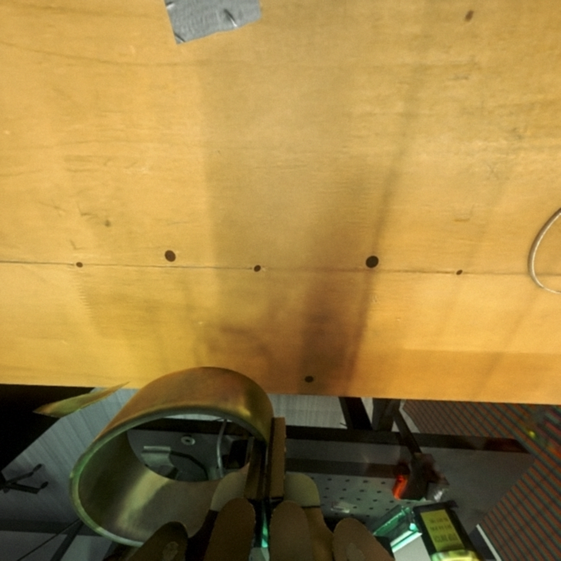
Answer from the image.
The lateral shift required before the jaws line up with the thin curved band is 0.193 m to the right.
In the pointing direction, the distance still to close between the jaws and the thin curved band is 0.033 m.
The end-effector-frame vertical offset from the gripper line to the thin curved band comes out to 0.125 m up.
